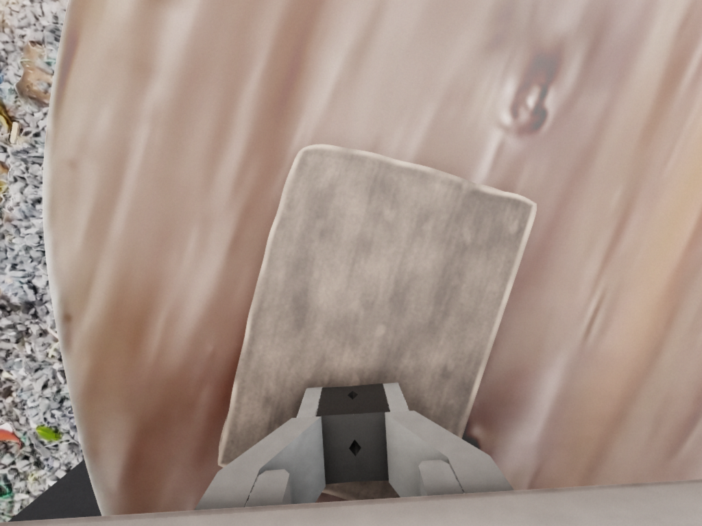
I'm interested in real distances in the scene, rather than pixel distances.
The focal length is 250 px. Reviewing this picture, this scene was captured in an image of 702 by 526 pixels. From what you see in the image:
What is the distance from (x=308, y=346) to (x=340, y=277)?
0.97 inches

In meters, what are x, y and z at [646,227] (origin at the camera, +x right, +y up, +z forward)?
(0.093, 0.011, 0.078)

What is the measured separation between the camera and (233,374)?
0.275 ft

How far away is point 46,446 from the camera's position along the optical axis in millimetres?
666

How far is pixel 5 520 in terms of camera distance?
0.709m

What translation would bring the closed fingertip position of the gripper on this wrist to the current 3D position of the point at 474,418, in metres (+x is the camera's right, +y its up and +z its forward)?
(0.040, -0.005, 0.001)

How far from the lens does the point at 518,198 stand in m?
0.076

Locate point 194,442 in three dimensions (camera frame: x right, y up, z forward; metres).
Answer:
(-0.054, -0.062, 0.086)

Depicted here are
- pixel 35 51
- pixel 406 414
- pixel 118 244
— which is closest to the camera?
pixel 406 414

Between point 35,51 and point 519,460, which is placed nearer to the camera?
point 519,460

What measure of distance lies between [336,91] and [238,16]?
1.46 inches

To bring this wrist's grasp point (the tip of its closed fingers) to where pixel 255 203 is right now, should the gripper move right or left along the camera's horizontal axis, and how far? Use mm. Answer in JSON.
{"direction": "left", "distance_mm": 32}

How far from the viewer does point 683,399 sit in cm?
8.3

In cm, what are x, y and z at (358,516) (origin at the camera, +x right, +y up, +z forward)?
(0.1, -3.0, 3.0)

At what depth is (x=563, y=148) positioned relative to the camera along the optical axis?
0.077 metres

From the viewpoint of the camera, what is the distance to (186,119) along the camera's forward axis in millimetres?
78

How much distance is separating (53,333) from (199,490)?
902 millimetres

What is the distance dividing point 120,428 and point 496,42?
17.5 centimetres

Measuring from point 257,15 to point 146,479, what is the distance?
0.158m

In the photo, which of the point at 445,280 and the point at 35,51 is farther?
the point at 35,51

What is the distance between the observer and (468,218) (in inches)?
3.02

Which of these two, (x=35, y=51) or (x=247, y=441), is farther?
(x=35, y=51)

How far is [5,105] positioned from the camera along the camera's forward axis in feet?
1.969

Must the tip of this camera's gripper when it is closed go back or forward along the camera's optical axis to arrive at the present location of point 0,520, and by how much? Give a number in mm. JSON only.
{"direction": "forward", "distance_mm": 624}

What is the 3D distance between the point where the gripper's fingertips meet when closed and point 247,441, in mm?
37

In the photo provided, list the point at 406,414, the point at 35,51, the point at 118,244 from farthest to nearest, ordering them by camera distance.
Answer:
the point at 35,51, the point at 118,244, the point at 406,414

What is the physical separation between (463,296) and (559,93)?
68mm
